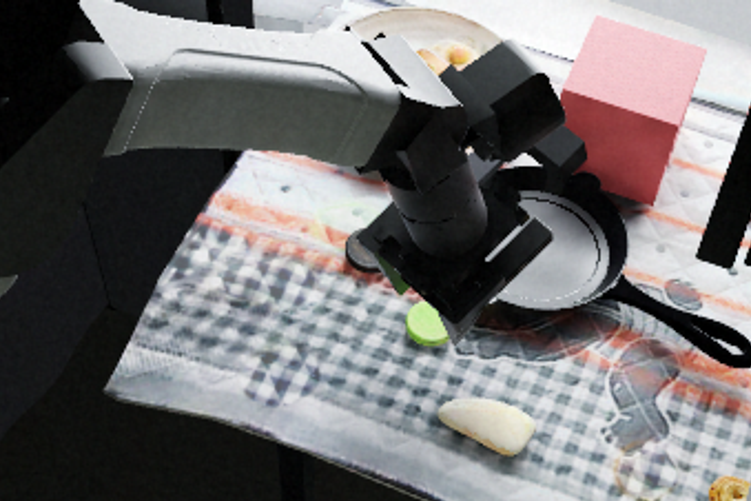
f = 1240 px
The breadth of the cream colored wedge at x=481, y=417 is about 3 cm.
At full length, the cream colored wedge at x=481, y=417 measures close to 7 cm.
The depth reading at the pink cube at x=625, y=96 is 101 cm.
